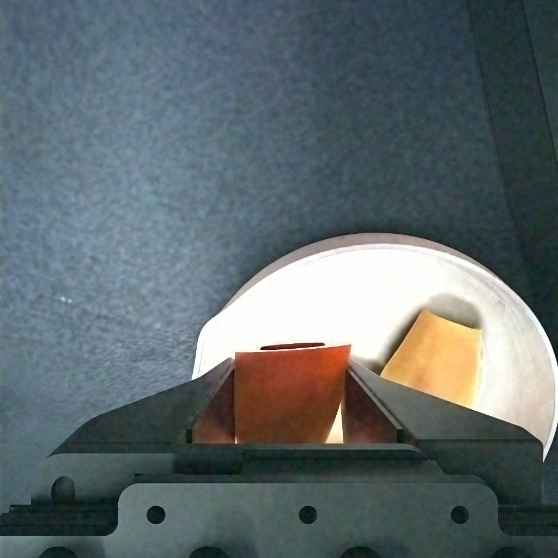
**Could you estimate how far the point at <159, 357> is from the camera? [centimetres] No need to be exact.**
24

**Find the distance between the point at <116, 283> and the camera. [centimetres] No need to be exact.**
23

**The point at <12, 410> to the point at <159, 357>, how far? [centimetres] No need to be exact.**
6

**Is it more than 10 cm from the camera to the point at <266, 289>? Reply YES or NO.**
YES

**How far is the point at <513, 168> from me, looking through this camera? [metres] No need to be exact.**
0.21

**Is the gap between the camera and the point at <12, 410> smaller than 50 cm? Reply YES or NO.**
YES

